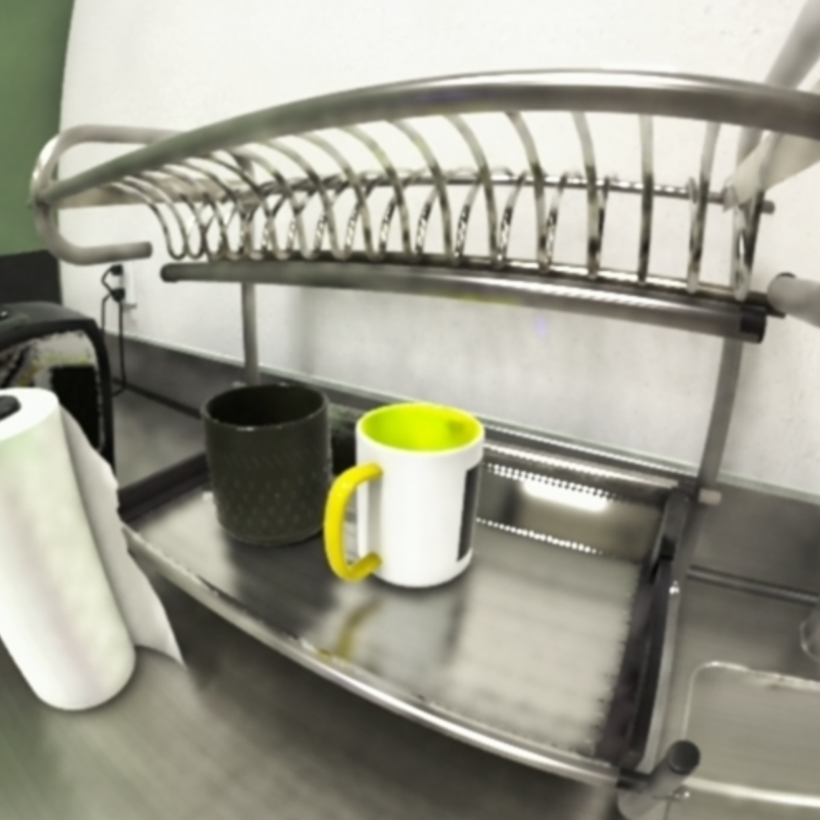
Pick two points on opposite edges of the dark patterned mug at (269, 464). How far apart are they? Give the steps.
Actual size ≈ 9.5 cm
Edge pixels: (208, 468), (332, 460)
Size in the image = √((332 − 208)² + (468 − 460)²) = 124 px
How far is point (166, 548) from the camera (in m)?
0.337
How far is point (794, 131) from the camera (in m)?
0.078
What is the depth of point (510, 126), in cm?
38.4
